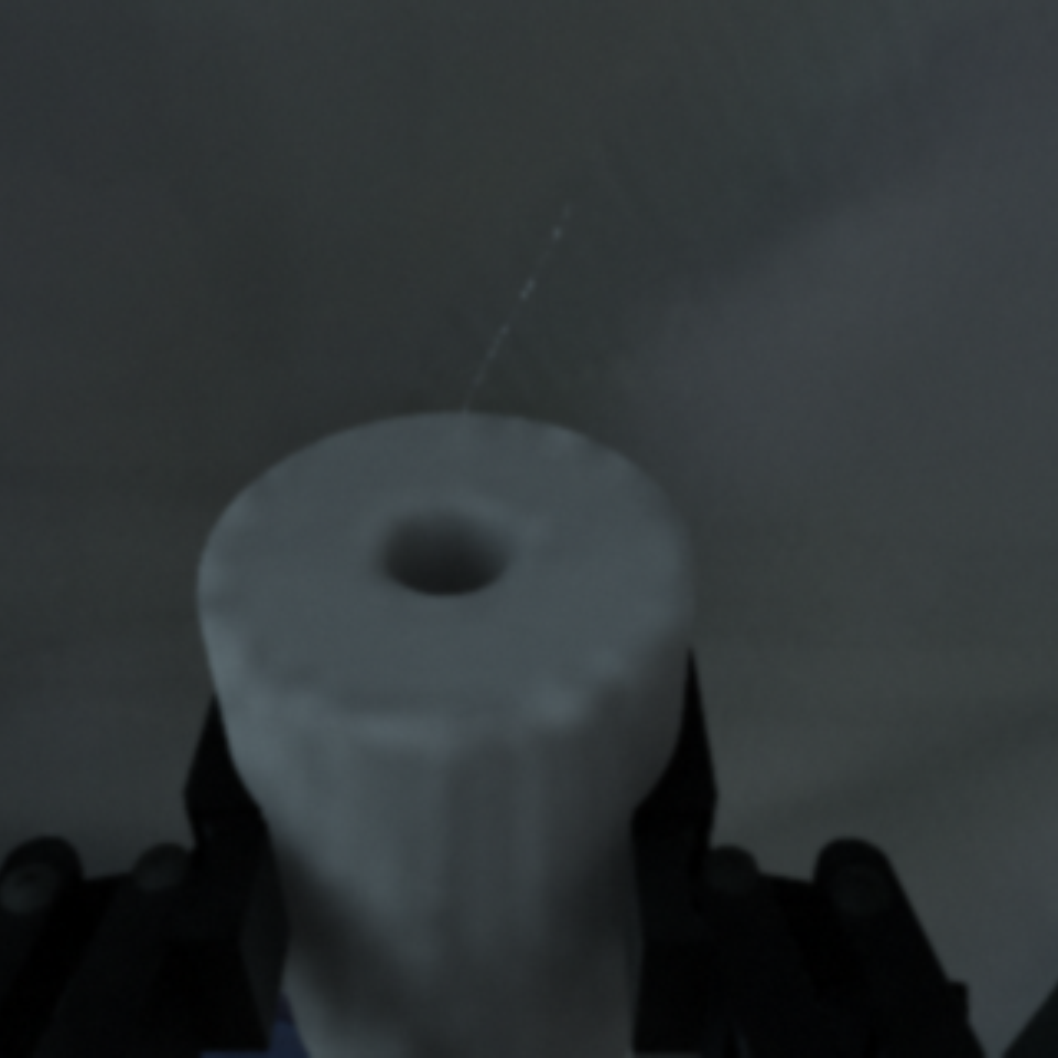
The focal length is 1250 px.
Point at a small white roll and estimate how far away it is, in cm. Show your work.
Position in the image: (464, 798)
Opposite edges: (225, 729), (681, 729)
Span in the image = 681 - 225 = 456 px
Real span ~ 3.6 cm
Depth = focal length * real span / span in the image = 1250 * 3.6 / 456 = 9.9 cm
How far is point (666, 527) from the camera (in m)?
0.104
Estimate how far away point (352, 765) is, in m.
0.090
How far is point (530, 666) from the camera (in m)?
0.091
